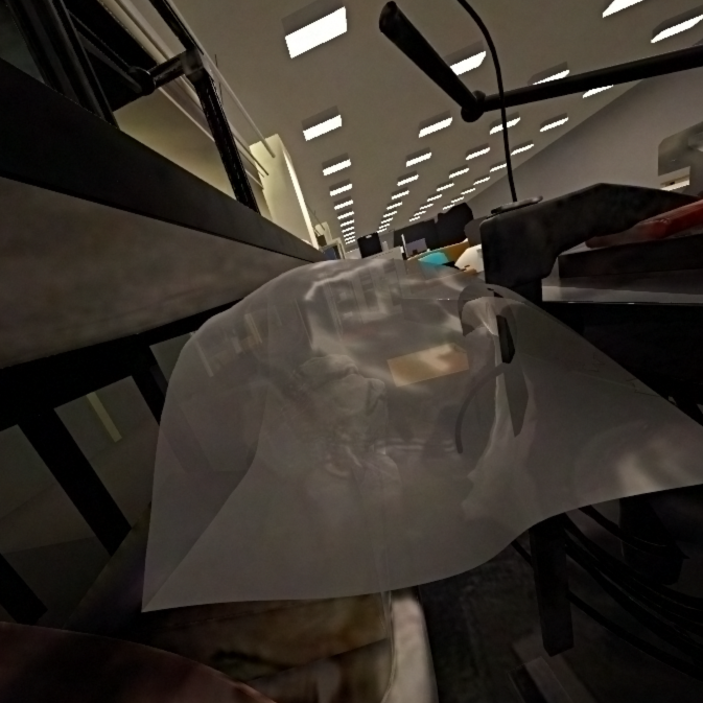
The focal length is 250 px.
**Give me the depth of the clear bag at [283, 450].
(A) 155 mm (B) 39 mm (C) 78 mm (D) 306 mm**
(A) 155 mm

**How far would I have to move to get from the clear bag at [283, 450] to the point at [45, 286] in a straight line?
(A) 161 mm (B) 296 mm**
(A) 161 mm

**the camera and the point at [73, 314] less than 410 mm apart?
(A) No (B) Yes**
(B) Yes

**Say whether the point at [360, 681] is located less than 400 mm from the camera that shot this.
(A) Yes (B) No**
(A) Yes

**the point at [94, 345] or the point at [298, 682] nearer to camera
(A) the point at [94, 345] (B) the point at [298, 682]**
(B) the point at [298, 682]

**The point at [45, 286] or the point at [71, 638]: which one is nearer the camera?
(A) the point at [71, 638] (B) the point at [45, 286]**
(B) the point at [45, 286]

